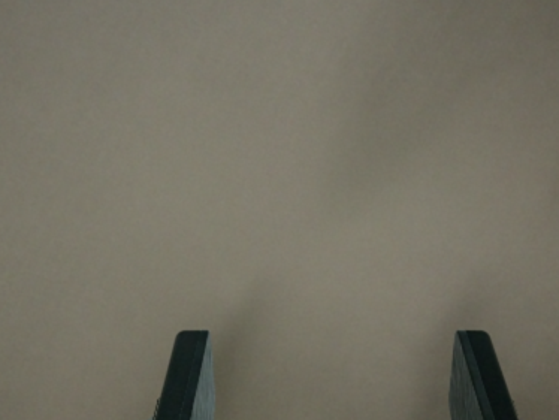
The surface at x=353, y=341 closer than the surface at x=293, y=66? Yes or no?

No.

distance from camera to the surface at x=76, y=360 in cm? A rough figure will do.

23 centimeters.

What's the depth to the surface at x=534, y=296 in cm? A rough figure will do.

22 centimeters.

